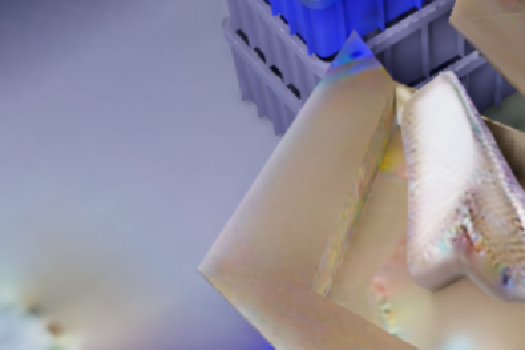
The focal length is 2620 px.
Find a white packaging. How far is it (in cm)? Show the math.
Pixel: (455, 244)
Opposite edges: (406, 236), (513, 174)
Apparent span = sqrt((513 - 406)^2 + (236 - 174)^2) = 124 px
True span ≈ 20.0 cm
Depth = focal length * true span / apparent span = 2620 * 20.0 / 124 = 422.6 cm
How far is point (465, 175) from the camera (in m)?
4.18
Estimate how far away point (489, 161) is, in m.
4.19
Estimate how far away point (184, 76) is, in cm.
504.5
